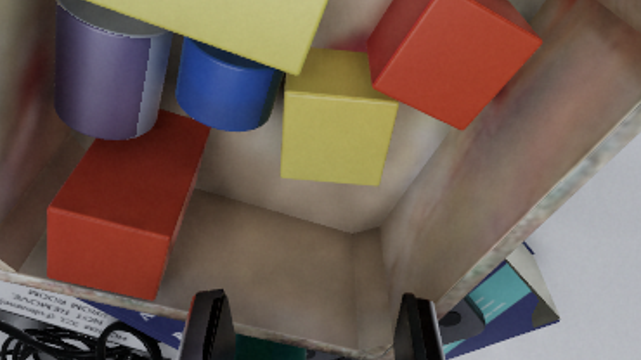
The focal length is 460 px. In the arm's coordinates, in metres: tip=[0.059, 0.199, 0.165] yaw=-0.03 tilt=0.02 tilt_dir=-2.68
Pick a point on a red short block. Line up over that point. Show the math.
Red short block: at (418, 47)
Where the gripper would land: (321, 142)
Error right in the image ~ 0.023 m
Error up in the image ~ 0.048 m
Image right, in the arm's axes = (cos(yaw), sin(yaw)) = (cos(-0.03), sin(-0.03)) = (1.000, -0.030)
Image up, in the arm's axes = (-sin(yaw), cos(yaw)) = (0.030, 1.000)
Move = error right * image right + error up * image up = 0.023 * (1.000, -0.030) + 0.048 * (0.030, 1.000) = (0.024, 0.047) m
New position = tip + move = (0.059, 0.199) + (0.024, 0.047) = (0.083, 0.246) m
Distance to move = sqrt(0.024**2 + 0.047**2) = 0.053 m
Lined up before moving (within 0.02 m)? 0.053 >= 0.02, so no
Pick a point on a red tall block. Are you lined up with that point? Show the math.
Red tall block: at (89, 217)
Where the gripper would land: (321, 142)
Error right in the image ~ -0.056 m
Error up in the image ~ 0.016 m, after correcting for the viewing angle (in raw pixels, the point is below the landing spot)
Image right, in the arm's axes = (cos(yaw), sin(yaw)) = (cos(-0.03), sin(-0.03)) = (1.000, -0.030)
Image up, in the arm's axes = (-sin(yaw), cos(yaw)) = (0.030, 1.000)
Move = error right * image right + error up * image up = -0.056 * (1.000, -0.030) + 0.016 * (0.030, 1.000) = (-0.056, 0.018) m
New position = tip + move = (0.059, 0.199) + (-0.056, 0.018) = (0.003, 0.217) m
Distance to move = sqrt((-0.056)**2 + 0.018**2) = 0.059 m
Lined up (within 0.02 m)? 0.059 >= 0.02, so no
